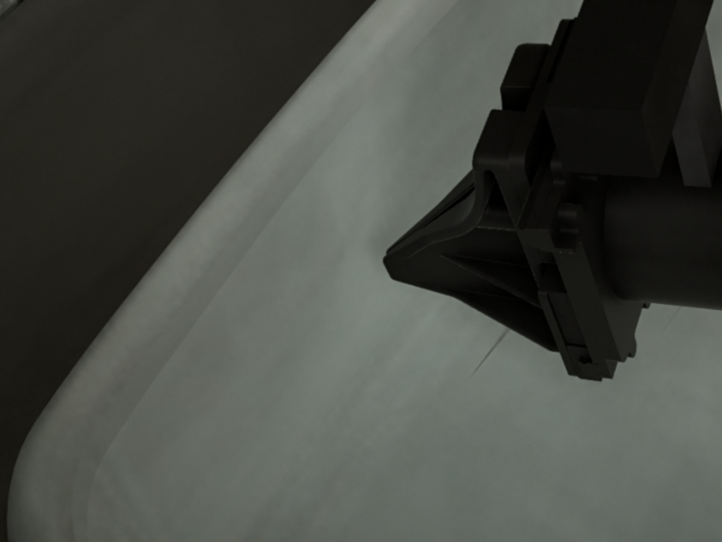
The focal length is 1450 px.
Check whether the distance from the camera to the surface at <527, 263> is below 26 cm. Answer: no
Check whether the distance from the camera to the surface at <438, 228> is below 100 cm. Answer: yes
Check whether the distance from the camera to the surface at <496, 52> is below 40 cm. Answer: no
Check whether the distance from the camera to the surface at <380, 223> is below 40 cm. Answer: no
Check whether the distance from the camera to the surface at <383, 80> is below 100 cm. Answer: yes
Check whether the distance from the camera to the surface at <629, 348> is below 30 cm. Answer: no
